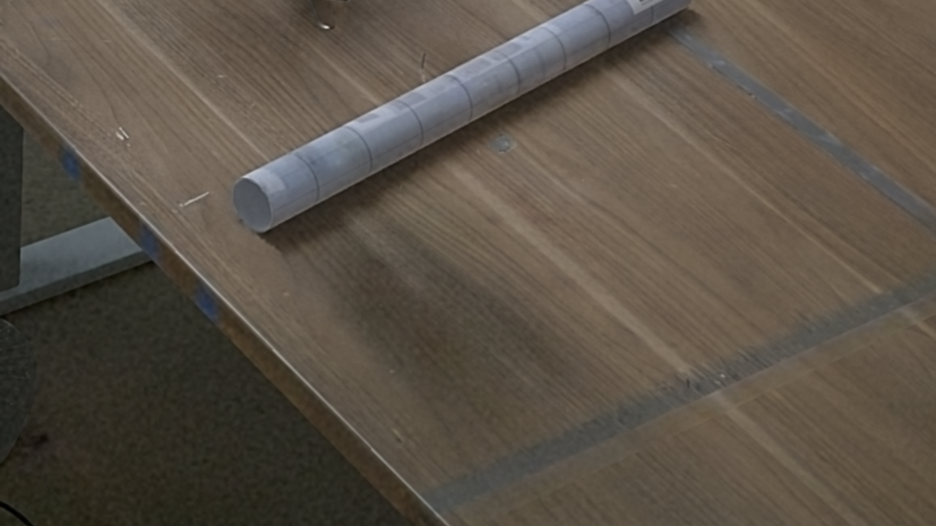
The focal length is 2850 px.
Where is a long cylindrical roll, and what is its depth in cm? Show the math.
Pixel: (535, 48)
Edge pixels: (450, 71), (475, 118)
Apparent size = sqrt((475 - 450)^2 + (118 - 71)^2) = 53 px
Real size: about 3.7 cm
Distance = focal length * real size / apparent size = 2850 * 3.7 / 53 = 199.0 cm
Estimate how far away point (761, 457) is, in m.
1.752
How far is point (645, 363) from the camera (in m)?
1.814
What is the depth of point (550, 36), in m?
2.055
